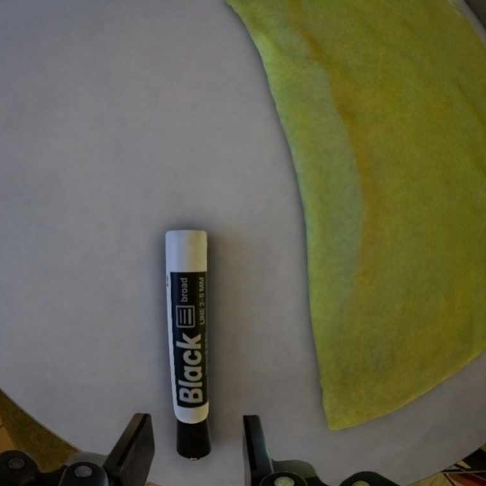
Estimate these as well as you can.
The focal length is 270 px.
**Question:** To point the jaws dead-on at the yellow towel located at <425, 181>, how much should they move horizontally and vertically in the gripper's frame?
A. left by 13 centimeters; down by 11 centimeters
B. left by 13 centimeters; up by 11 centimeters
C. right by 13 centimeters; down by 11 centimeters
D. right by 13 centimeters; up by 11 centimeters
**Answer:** D.

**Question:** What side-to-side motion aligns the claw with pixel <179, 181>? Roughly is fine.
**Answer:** Left by 1 centimeter

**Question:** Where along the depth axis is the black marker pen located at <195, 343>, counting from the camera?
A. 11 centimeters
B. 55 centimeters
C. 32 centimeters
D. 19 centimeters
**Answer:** A.

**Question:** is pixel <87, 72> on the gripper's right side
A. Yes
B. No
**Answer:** B.

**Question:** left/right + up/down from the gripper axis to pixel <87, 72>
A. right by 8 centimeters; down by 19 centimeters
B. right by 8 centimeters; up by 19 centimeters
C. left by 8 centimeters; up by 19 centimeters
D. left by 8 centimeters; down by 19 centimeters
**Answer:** C.

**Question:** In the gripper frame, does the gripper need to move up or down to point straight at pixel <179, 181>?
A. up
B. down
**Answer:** A.

